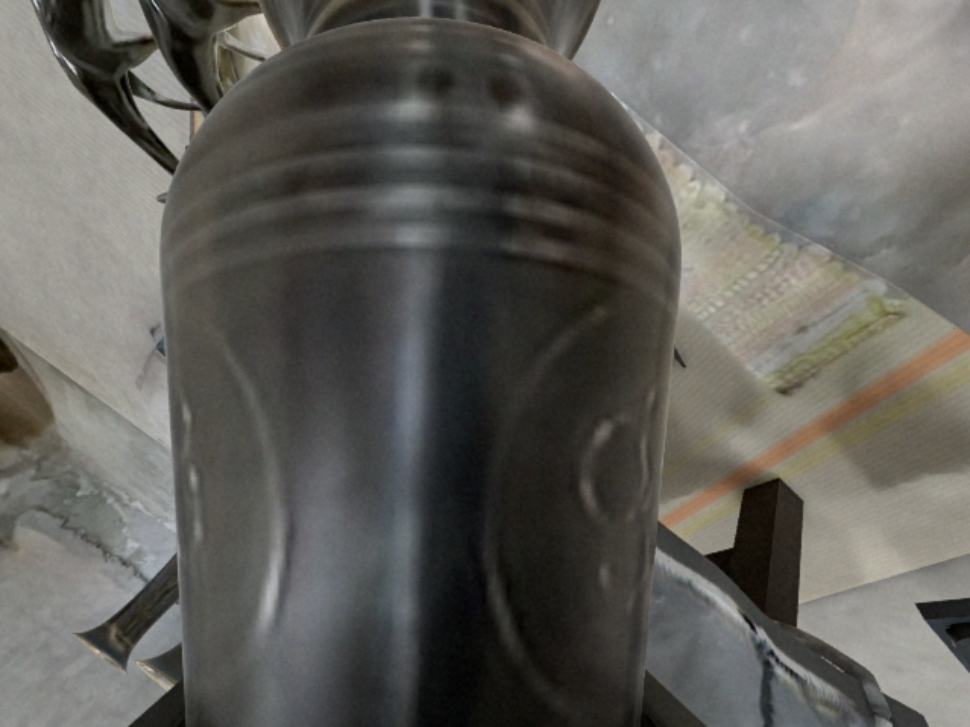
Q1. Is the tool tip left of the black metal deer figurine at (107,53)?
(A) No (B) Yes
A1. A

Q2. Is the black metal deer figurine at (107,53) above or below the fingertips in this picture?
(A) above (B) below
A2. A

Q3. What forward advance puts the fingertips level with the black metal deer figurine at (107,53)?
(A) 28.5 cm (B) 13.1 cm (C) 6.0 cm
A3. A

